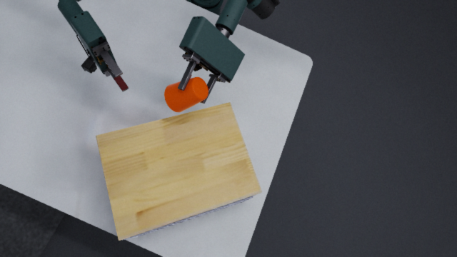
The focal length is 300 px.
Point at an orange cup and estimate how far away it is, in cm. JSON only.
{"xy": [195, 93], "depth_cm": 65.3}
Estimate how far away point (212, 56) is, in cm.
67.0
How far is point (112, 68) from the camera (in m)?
0.672
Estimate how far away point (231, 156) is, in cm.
78.8
